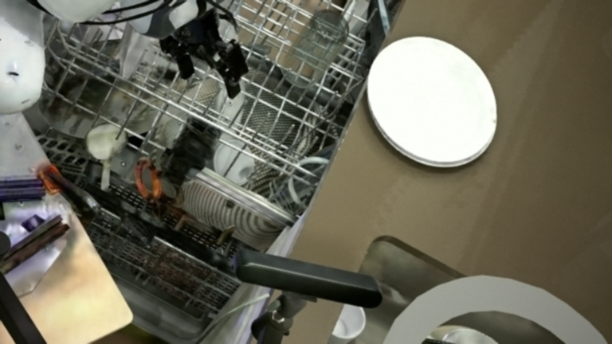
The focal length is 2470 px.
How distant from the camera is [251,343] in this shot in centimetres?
329.7

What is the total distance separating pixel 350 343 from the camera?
3604mm

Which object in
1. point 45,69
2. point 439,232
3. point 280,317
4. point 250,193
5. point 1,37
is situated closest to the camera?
point 280,317

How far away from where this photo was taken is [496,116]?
3599 mm

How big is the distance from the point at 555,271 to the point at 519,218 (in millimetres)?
92

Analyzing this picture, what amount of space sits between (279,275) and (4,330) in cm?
75.0

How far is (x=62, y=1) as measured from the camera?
3.046m

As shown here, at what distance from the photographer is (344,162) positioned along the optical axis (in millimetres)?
3474

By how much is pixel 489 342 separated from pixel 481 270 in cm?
11.1

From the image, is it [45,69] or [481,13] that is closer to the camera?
[481,13]

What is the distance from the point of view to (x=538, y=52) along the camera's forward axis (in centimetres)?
367.7

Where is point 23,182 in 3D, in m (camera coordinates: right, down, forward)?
(-0.396, 0.015, 3.463)

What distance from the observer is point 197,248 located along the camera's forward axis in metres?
3.900

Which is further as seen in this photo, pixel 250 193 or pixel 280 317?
pixel 250 193

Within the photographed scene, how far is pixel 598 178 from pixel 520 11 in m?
0.286

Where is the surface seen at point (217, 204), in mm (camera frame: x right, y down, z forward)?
(-143, 53, 4017)

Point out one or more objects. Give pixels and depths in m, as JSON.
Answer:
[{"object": "clear glass", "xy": [328, 39], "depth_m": 3.766}, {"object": "white plate", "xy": [411, 72], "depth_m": 3.559}]

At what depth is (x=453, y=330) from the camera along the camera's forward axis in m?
3.515
